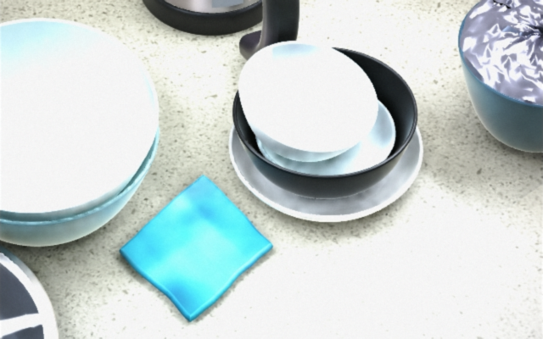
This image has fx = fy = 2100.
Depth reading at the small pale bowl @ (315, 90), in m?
1.98 m
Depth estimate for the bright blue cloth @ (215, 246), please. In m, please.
1.89 m
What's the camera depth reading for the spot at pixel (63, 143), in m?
1.95 m
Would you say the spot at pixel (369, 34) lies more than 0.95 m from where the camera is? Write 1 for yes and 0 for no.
1
